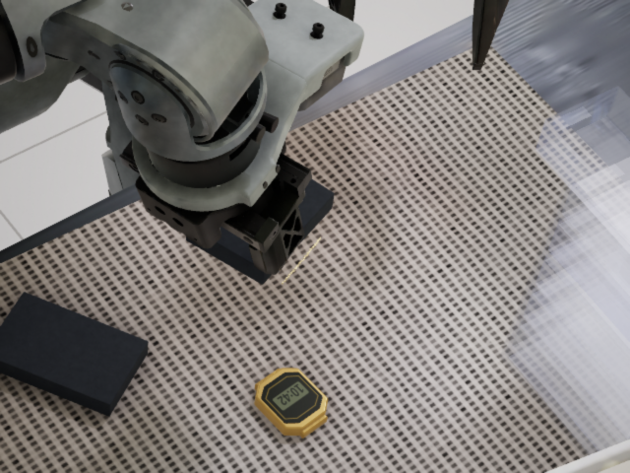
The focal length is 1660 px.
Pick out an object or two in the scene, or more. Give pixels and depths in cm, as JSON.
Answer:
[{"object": "gold digital watch", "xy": [306, 409], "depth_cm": 88.2}]

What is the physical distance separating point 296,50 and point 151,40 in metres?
0.117

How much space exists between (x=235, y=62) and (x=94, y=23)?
0.180 feet

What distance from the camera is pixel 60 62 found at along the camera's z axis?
1019 mm

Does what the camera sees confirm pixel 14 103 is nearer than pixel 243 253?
No

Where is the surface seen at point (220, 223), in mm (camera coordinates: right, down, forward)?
(-41, -6, 719)

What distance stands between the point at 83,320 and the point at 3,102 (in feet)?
0.602

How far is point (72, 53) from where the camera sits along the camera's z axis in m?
0.647

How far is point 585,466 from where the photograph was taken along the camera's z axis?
2.011 feet

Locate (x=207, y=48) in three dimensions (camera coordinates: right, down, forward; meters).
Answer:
(-0.040, -0.070, 0.619)

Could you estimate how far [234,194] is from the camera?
2.277ft

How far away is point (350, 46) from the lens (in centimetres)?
73.4

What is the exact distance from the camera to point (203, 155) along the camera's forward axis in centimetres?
66.3

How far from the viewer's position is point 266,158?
0.699 meters

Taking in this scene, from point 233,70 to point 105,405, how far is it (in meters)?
0.293

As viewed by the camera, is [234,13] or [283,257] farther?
[283,257]

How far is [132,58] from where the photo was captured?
24.34 inches

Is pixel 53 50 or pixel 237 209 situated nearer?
pixel 53 50
